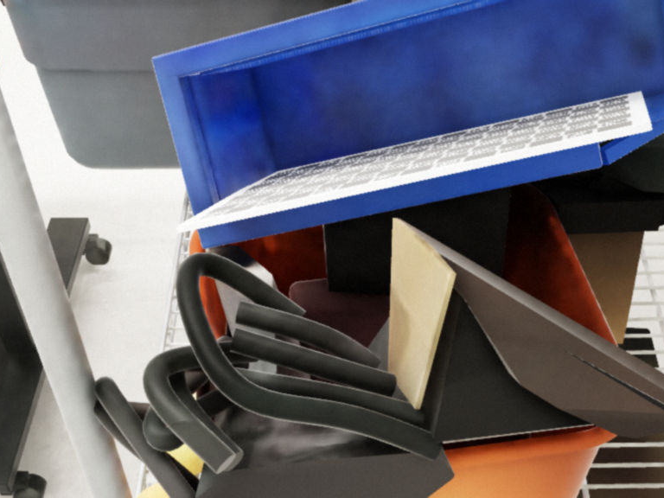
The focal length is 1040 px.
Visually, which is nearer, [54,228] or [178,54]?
[178,54]

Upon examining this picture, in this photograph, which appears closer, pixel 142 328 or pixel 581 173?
pixel 581 173

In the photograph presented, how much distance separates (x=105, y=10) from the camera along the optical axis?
99.5 cm

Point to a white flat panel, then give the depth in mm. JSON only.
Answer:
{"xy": [428, 152], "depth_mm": 699}

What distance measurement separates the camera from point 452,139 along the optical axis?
2.445 ft

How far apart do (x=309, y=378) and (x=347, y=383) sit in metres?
0.142

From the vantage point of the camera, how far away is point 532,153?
1.915 feet

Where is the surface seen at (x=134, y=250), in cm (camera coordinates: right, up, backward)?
(-38.9, -0.3, -205.6)

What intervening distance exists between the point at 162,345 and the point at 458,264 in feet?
1.575

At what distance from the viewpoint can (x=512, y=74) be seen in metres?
0.771

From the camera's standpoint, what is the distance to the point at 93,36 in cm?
101.8

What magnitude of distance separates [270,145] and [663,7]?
1.037 feet

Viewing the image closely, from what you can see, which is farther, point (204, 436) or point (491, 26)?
point (491, 26)

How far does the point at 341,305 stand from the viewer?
2.591 ft

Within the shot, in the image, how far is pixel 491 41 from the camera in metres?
0.769

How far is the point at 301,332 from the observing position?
1.975 ft

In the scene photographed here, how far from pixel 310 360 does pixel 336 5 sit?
1.633ft

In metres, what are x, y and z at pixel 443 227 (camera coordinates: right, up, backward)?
(0.079, 0.015, -0.737)
